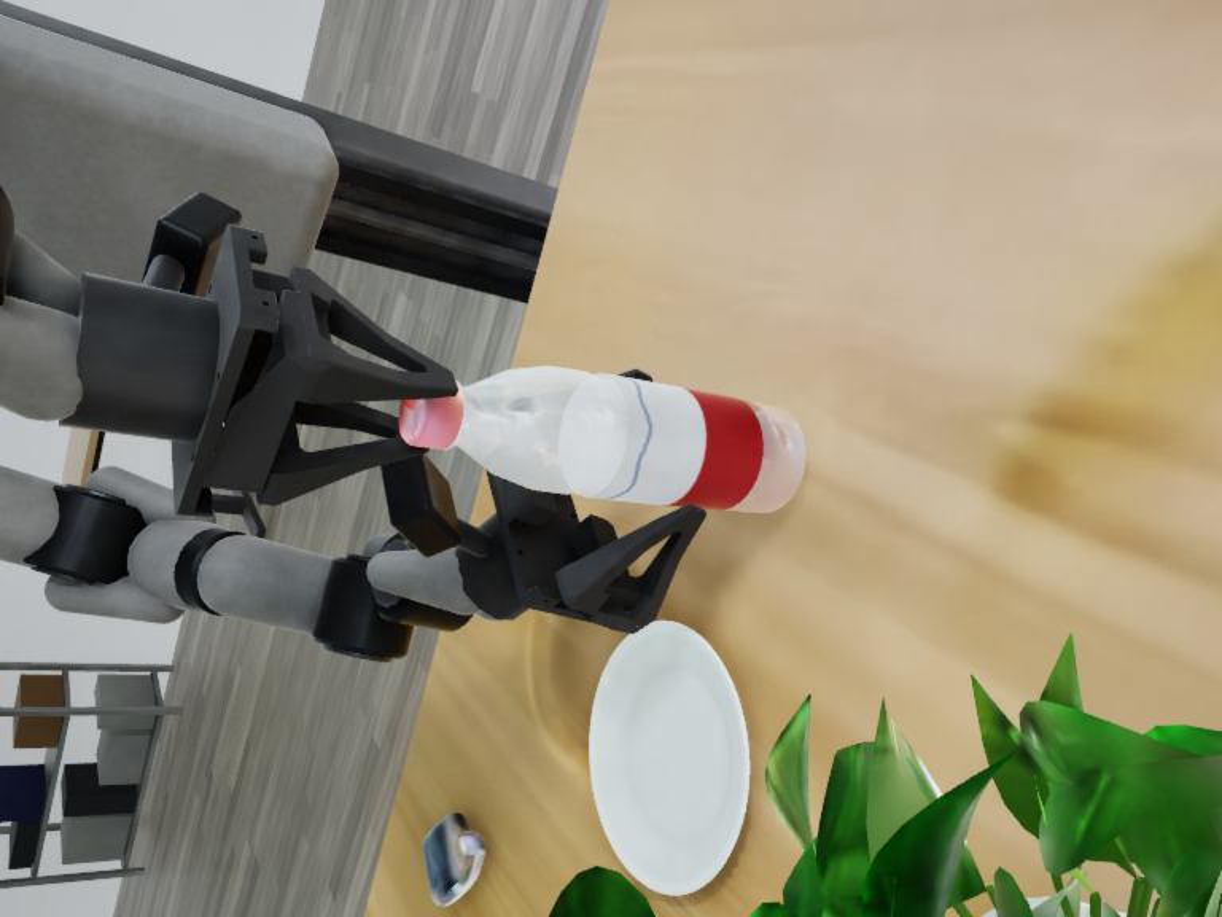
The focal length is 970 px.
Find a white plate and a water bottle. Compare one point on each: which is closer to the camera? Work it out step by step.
White plate: pixel (670, 764), depth ≈ 58.3 cm
Water bottle: pixel (680, 441), depth ≈ 47.1 cm
Comparison: 47.1 < 58.3
Closer to the camera: water bottle
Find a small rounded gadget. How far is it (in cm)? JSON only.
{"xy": [451, 847], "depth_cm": 76.0}
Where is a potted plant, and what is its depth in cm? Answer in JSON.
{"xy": [1151, 803], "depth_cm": 18.4}
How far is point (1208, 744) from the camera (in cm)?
17.8
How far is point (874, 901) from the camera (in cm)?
21.8
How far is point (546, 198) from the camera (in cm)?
101.3
